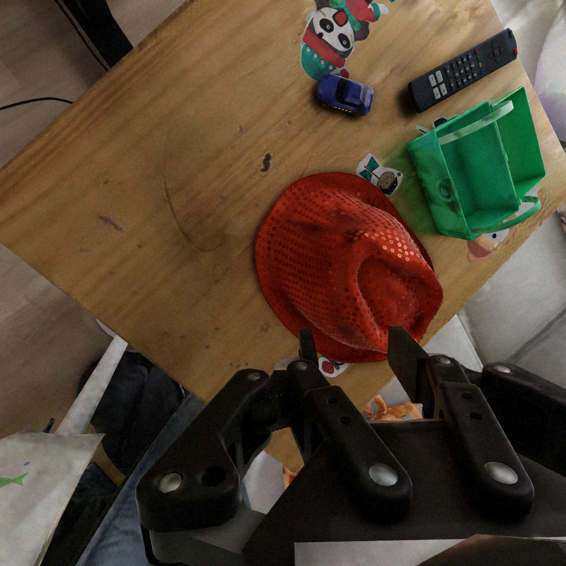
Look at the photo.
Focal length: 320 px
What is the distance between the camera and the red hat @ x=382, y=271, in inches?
13

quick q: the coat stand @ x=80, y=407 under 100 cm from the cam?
Yes.

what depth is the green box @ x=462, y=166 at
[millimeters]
430

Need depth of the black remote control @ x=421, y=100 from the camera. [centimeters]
38

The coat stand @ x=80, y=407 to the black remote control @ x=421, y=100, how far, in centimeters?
68

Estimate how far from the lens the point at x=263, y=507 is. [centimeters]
107

